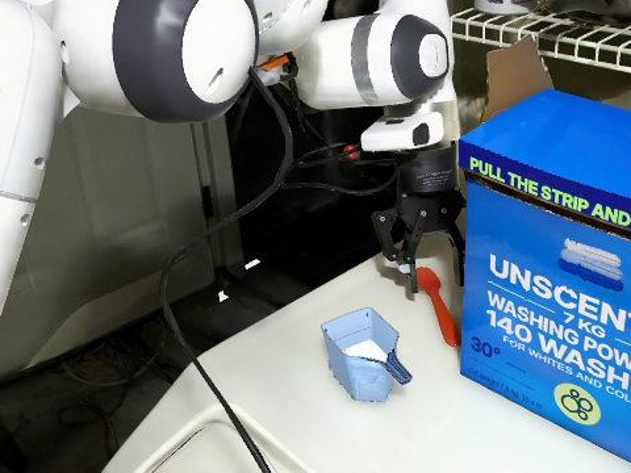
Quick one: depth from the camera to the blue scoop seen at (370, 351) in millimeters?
approx. 906 millimetres

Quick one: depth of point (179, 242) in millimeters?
approx. 2300 millimetres

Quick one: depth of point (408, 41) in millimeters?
approx. 822 millimetres

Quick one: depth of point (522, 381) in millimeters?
approx. 837 millimetres

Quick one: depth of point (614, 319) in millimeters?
approx. 715 millimetres

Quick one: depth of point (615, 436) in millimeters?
approx. 776 millimetres

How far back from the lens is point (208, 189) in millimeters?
approx. 2270 millimetres

